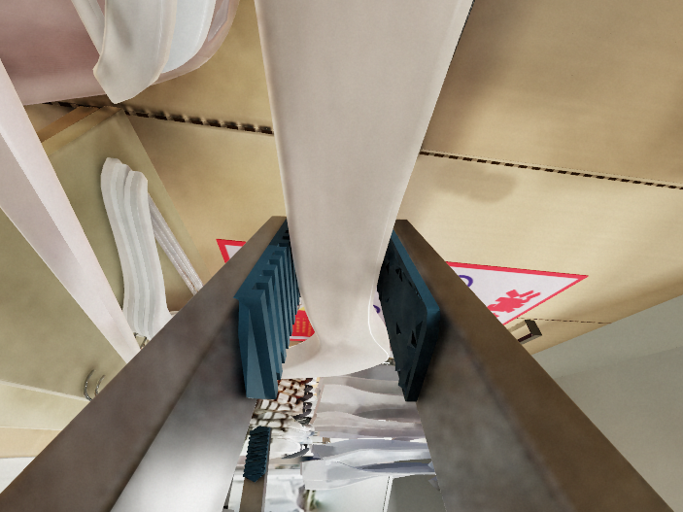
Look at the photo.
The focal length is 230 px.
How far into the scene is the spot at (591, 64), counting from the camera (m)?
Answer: 0.287 metres.
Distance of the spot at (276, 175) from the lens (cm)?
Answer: 41.6 centimetres.
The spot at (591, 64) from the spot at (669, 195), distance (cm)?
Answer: 37.3 centimetres.
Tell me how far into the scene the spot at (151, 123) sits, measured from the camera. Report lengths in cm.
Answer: 35.0 centimetres.
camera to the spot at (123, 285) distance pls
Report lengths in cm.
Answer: 37.0 centimetres.
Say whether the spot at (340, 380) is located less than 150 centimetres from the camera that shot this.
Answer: Yep.
